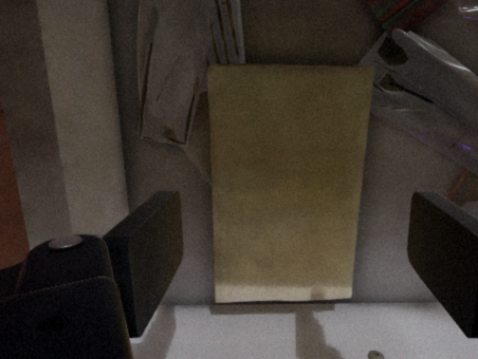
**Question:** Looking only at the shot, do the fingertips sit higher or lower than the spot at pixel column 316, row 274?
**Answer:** higher

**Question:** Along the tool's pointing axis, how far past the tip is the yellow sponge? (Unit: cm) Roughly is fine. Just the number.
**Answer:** 5

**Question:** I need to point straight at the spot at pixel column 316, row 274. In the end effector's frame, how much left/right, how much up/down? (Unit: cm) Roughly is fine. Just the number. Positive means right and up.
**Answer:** (1, -5)

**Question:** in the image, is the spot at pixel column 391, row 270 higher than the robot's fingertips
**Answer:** no

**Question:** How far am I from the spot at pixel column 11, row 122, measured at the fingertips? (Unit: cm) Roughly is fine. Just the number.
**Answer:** 10

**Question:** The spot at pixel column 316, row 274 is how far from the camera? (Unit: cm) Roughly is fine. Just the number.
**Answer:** 17

